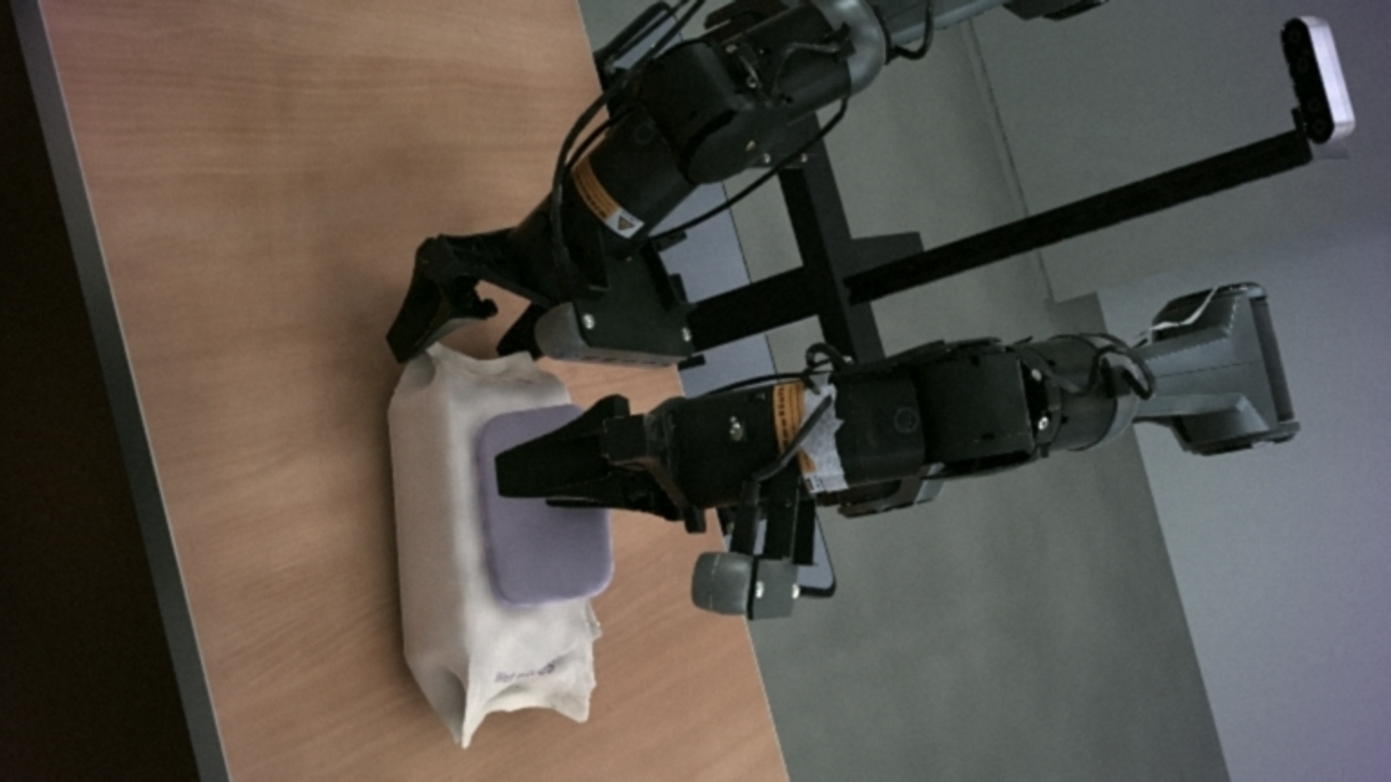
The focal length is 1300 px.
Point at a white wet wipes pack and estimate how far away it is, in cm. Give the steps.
Position in the image: (544, 565)
Endpoints: (398, 549), (610, 534)
Apparent span = √((610 − 398)² + (549 − 534)²) = 213 px
Physical span ≈ 12.7 cm
Distance from the camera = focal length × physical span / apparent span = 1300 × 12.7 / 213 = 77.5 cm
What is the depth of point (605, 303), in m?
0.720
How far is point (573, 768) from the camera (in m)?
0.835
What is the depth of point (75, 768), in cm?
86.4
